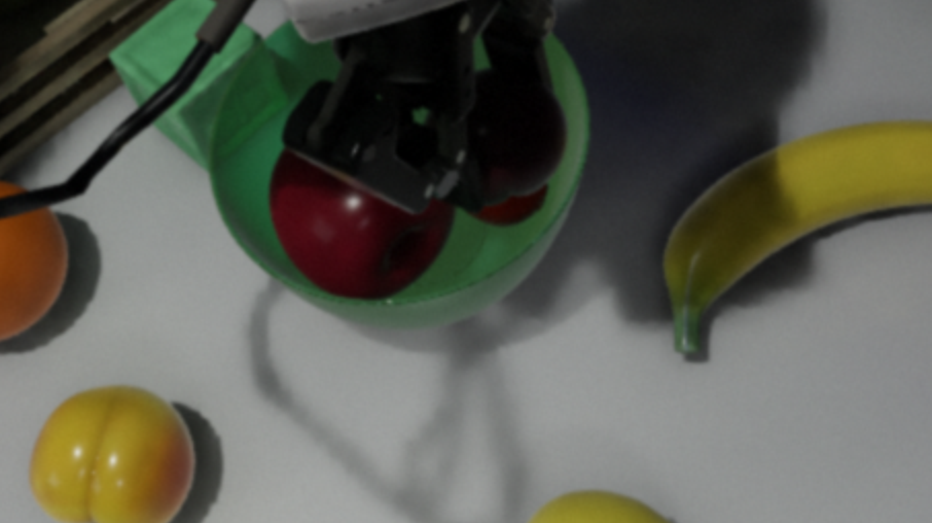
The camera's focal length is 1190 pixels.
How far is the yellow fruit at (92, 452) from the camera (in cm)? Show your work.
Physical size ≈ 6.2 cm
Endpoints: (35, 440), (193, 475)
Apparent size = √((193 − 35)² + (475 − 440)²) = 162 px
Depth = focal length × physical size ÷ apparent size = 1190 × 6.2 ÷ 162 = 45.5 cm
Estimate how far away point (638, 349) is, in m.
0.482
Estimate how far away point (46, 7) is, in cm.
66.0
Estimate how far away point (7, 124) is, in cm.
58.4
